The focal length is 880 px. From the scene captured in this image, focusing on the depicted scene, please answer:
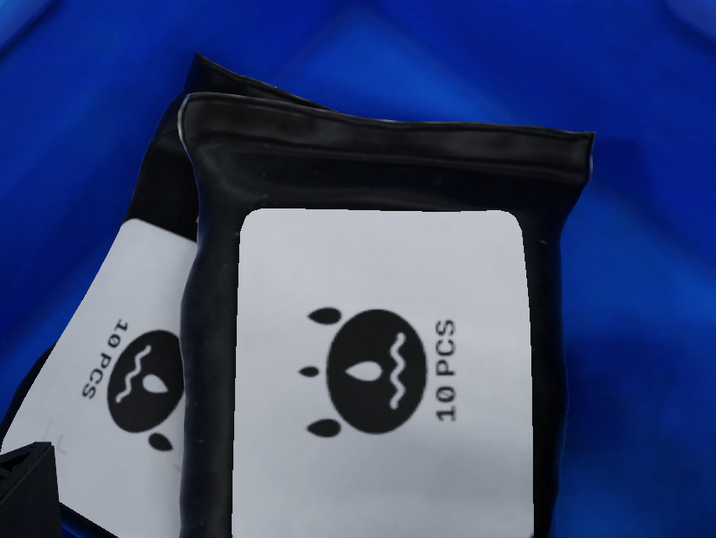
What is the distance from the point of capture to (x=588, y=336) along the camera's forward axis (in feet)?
0.676

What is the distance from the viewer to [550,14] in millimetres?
190

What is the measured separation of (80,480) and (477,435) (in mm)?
91

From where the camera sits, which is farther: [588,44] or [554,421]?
[588,44]

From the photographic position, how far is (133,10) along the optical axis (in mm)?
217

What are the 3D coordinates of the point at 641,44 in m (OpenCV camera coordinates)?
(0.057, -0.045, 0.175)

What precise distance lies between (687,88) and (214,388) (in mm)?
109

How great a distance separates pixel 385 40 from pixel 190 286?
0.108 m

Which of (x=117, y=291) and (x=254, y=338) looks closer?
(x=254, y=338)

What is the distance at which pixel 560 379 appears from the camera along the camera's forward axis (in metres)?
0.166

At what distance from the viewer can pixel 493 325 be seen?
16.4 centimetres

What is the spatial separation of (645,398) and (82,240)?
15.3 centimetres

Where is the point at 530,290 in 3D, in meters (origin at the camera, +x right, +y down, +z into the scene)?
(0.033, 0.004, 0.167)

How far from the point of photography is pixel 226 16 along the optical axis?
0.233 meters

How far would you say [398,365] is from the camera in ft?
0.535

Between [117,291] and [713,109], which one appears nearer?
[713,109]

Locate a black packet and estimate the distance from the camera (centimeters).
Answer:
[316, 288], 16.7 centimeters

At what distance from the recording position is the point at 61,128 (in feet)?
0.725
